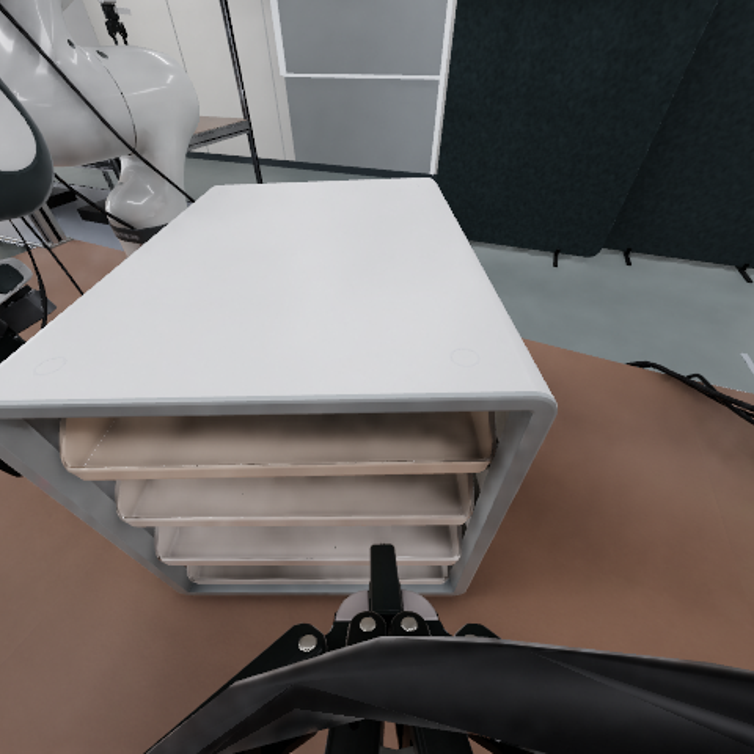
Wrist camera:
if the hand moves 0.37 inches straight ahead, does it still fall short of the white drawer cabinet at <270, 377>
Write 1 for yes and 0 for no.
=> 1
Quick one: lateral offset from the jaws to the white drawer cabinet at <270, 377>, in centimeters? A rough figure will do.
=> left by 5 centimeters
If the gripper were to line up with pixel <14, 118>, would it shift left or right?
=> left
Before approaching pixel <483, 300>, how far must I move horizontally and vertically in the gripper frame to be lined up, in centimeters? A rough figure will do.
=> right by 6 centimeters / up by 12 centimeters
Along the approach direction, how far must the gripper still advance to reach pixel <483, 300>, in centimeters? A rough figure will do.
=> 7 centimeters
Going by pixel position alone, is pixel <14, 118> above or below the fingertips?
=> above
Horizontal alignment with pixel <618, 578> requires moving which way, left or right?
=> right
